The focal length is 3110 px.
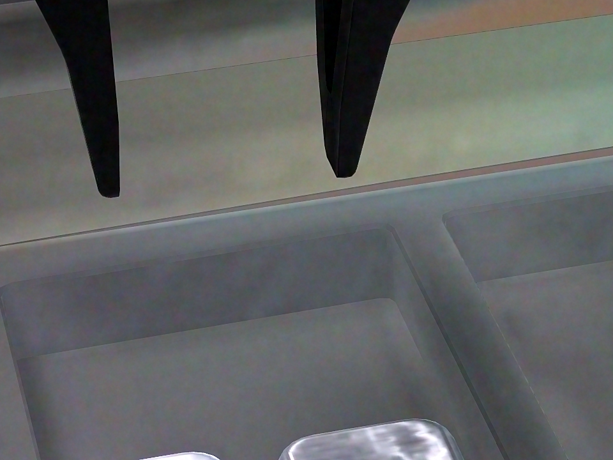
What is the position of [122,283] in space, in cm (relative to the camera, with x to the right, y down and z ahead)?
(-4.1, 1.2, 69.1)

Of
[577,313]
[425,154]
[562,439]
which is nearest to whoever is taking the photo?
[562,439]

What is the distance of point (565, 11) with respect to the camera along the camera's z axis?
0.829 metres

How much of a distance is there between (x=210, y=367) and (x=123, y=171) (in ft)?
0.556

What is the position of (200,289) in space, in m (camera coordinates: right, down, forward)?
(-0.024, 0.013, 0.695)

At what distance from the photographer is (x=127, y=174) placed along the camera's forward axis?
0.846m

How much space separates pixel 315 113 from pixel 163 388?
0.191 meters

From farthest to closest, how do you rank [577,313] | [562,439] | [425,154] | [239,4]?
[425,154] → [239,4] → [577,313] → [562,439]

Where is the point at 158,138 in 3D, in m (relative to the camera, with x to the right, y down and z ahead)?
(-0.040, -0.025, 0.843)

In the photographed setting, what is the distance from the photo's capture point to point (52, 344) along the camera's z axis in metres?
0.694

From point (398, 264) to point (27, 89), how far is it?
145mm

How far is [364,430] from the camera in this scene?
0.633m

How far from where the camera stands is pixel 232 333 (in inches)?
27.42

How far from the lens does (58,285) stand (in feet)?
2.256

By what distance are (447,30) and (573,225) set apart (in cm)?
12.8

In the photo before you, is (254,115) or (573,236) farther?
(254,115)

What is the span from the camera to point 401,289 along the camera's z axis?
2.274 ft

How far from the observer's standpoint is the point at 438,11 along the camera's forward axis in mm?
818

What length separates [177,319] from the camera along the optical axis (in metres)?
0.697

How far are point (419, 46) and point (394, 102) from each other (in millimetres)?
17

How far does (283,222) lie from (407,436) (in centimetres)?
8.8

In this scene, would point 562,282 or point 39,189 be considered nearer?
point 562,282

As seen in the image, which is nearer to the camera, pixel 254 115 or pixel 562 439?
pixel 562 439
